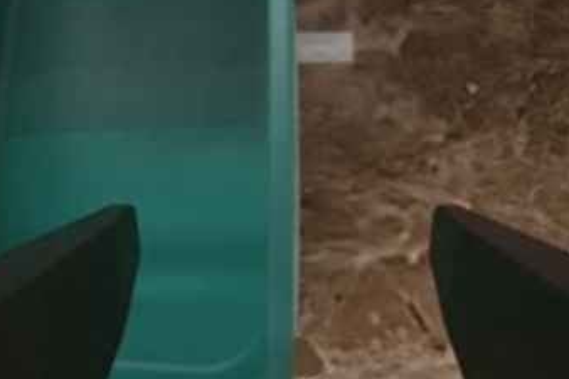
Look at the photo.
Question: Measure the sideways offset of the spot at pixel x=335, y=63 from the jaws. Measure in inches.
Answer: right 0.9 in

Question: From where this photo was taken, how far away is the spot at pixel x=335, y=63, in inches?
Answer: about 9.2 in

